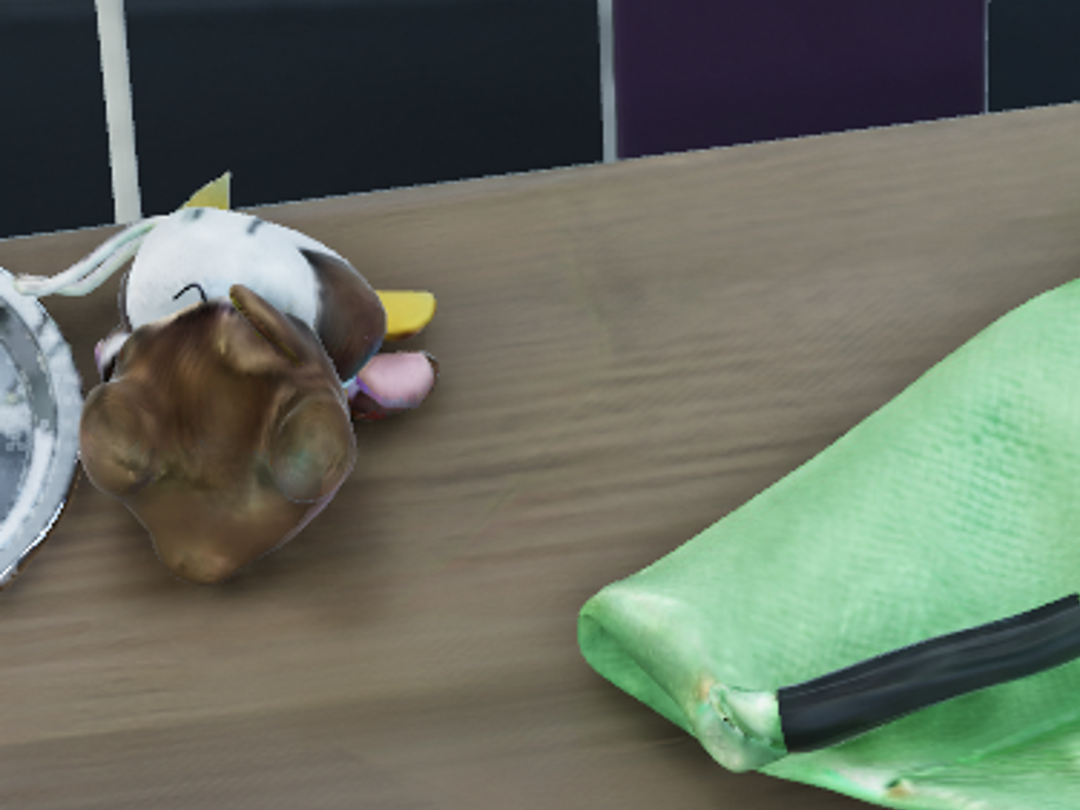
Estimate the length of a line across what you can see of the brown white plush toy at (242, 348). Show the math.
True size: about 5.4 cm
Endpoints: (176, 212), (321, 511)
Apparent size = sqrt((321 - 176)^2 + (511 - 212)^2) = 332 px
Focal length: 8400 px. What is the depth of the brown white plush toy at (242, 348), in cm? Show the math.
Distance = focal length * true size / apparent size = 8400 * 5.4 / 332 = 136.6 cm
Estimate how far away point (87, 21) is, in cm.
203.4
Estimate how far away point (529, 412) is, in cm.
136.8
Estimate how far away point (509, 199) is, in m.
1.40
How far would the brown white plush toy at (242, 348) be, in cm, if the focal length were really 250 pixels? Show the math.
Distance = focal length * true size / apparent size = 250 * 5.4 / 332 = 4.1 cm
